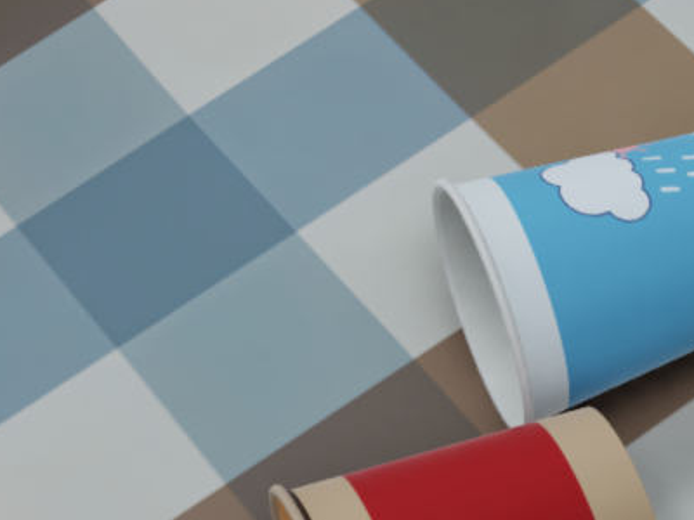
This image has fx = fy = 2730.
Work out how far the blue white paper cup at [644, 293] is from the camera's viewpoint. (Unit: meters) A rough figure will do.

0.69

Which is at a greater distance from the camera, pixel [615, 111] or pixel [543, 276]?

pixel [615, 111]

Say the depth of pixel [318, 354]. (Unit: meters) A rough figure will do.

0.77

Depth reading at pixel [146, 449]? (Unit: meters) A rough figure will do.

0.76

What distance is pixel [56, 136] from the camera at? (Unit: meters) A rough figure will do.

0.85

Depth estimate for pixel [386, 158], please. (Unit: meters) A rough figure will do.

0.81

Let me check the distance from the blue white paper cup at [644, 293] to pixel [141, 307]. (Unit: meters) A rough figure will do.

0.17

